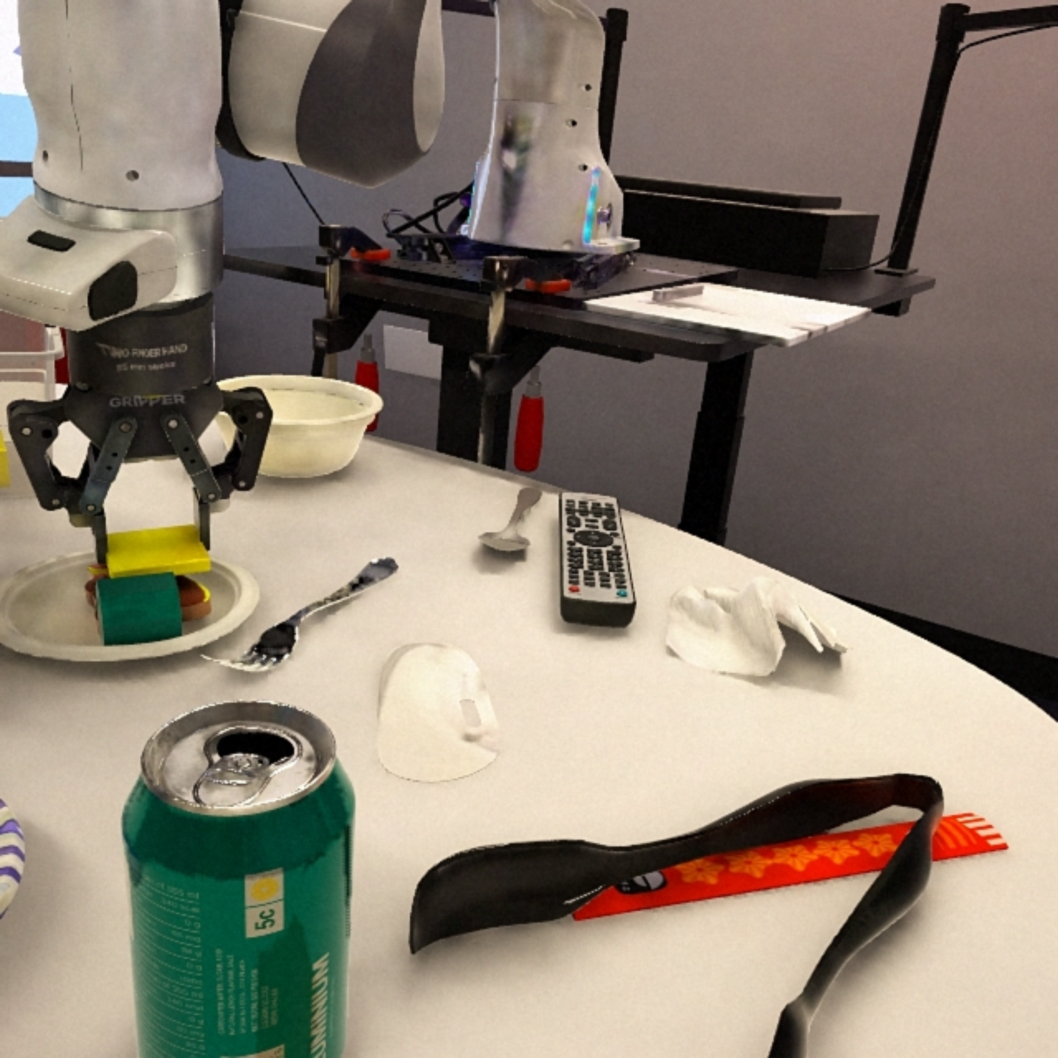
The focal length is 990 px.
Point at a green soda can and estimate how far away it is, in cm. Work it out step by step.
Pixel: (217, 962)
Edges: (126, 878), (353, 878)
Apparent size = 353 − 126 = 227 px
Real size ≈ 6.3 cm
Depth = focal length × real size ÷ apparent size = 990 × 6.3 ÷ 227 = 27.5 cm
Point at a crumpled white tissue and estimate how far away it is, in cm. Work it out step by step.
Pixel: (744, 629)
Edges: (667, 626), (828, 626)
Apparent size = 828 − 667 = 161 px
Real size ≈ 10.0 cm
Depth = focal length × real size ÷ apparent size = 990 × 10.0 ÷ 161 = 61.5 cm
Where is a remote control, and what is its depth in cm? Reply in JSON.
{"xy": [587, 589], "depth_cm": 64.6}
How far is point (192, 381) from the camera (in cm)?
53.5
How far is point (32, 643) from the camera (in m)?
0.528
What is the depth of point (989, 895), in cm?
43.9
